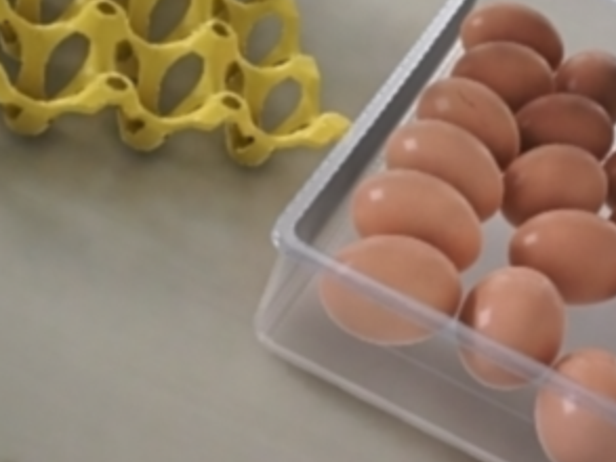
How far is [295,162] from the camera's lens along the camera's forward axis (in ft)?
1.858

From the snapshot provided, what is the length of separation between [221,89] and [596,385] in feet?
0.663

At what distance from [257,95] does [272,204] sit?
0.051 meters

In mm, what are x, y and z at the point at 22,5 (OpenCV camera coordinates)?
(-124, -98, 550)

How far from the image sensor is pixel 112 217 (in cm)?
50.1

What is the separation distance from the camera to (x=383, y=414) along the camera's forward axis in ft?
1.548

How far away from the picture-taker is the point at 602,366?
1.493 feet

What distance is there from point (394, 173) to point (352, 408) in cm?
10.3

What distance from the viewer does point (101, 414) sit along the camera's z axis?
43.0cm

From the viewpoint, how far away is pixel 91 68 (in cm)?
51.1

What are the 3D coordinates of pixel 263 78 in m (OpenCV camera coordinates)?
(-0.019, -0.068, 0.553)

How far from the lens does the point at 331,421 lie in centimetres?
46.1

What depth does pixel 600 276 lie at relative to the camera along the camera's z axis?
1.690ft
